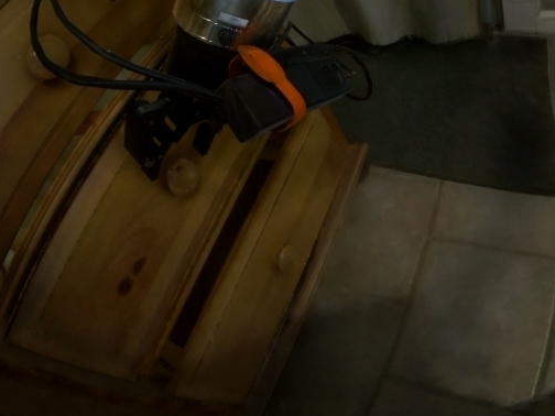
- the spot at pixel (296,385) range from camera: 67.2 cm.
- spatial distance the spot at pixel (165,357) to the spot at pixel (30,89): 42.8 cm.
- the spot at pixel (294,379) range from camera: 68.2 cm.
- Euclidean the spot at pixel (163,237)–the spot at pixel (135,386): 22.4 cm.
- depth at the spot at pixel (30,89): 26.1 cm.
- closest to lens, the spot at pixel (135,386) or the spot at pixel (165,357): The spot at pixel (135,386).
